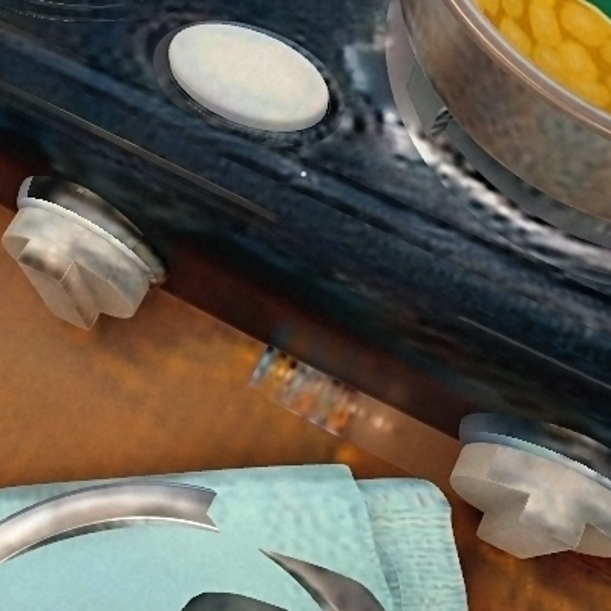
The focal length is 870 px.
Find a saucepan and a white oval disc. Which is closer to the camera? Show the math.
Saucepan: at (545, 144), depth: about 11.7 cm
White oval disc: at (284, 91), depth: about 14.8 cm
Depths: 11.7 < 14.8
Answer: saucepan
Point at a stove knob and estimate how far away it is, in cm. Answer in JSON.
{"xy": [558, 515], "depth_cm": 13.6}
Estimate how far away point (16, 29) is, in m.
0.160
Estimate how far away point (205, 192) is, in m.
0.145
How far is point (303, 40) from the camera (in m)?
0.156
